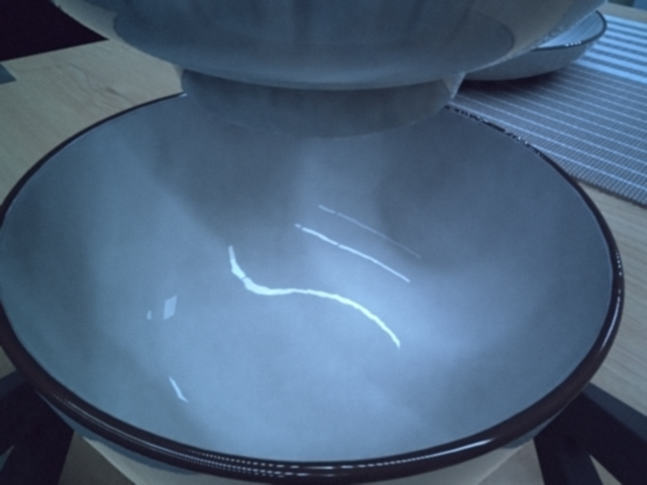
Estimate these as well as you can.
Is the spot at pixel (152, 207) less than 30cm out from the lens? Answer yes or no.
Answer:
yes
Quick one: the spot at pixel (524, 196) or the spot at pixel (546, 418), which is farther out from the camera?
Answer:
I'd go with the spot at pixel (524, 196).
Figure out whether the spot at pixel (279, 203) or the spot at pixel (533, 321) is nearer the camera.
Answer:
Looks like the spot at pixel (533, 321).
